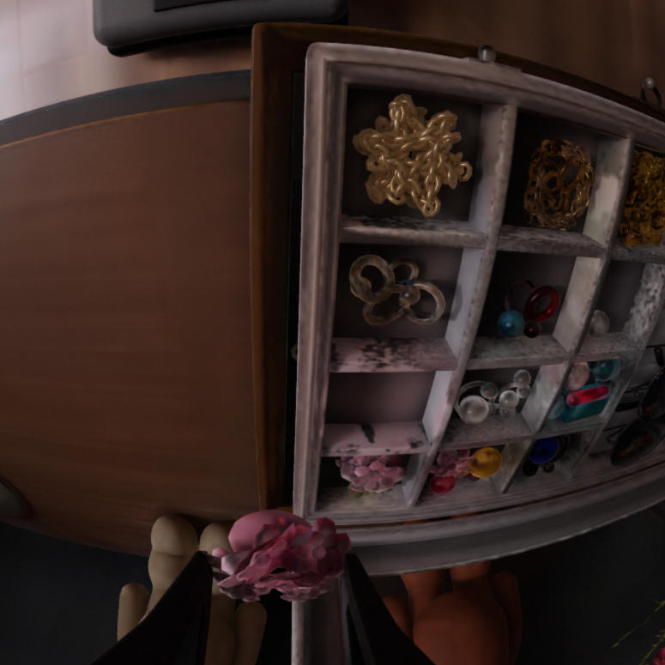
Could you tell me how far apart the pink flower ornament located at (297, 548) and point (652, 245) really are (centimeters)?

Around 18.3 centimeters, point to point.

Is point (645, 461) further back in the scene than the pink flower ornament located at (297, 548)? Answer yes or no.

yes

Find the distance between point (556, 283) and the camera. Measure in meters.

It's roughly 0.141 meters from the lens.

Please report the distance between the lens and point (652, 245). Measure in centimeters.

Maybe 13.1 centimeters.

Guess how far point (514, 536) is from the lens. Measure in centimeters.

Its depth is about 18.9 centimeters.

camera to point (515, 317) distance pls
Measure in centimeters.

13.8 centimeters from the camera.

